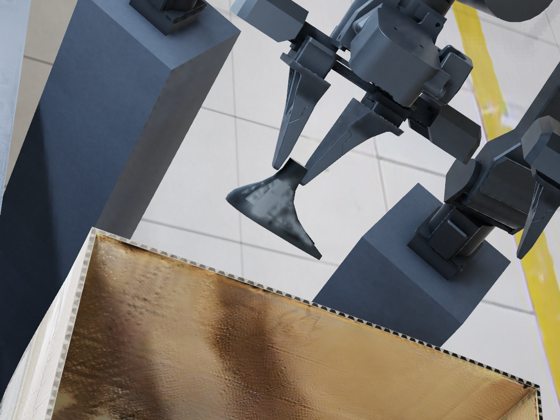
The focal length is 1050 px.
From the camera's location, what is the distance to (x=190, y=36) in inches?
47.77

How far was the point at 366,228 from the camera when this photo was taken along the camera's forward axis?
252.6 centimetres

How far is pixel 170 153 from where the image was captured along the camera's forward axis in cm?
139.0

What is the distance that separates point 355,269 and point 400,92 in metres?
0.52

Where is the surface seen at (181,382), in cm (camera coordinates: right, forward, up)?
(-9.4, 100.4, -16.5)

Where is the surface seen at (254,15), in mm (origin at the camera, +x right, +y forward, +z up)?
(-16, 664, 124)

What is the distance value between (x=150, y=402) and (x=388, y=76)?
1.687 ft

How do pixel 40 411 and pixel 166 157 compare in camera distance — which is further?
pixel 166 157

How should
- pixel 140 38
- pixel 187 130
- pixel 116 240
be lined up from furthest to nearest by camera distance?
pixel 187 130
pixel 140 38
pixel 116 240

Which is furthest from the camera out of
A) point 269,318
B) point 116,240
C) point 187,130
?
point 187,130

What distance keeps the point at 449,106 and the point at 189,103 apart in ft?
2.10

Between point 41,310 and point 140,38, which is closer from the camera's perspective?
point 140,38

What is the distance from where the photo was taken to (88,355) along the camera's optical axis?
3.208 feet

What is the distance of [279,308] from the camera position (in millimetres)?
918

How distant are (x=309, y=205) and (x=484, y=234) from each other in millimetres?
1395

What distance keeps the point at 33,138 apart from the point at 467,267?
572 mm

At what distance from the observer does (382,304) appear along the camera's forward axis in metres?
1.15

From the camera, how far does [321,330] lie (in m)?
0.94

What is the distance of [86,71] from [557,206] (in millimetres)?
649

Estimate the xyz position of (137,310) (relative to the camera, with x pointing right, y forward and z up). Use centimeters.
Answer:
(-12.6, 92.7, -8.9)

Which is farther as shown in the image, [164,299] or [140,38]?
[140,38]

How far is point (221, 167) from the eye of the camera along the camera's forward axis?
2.44m

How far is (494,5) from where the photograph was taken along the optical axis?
61.4 centimetres
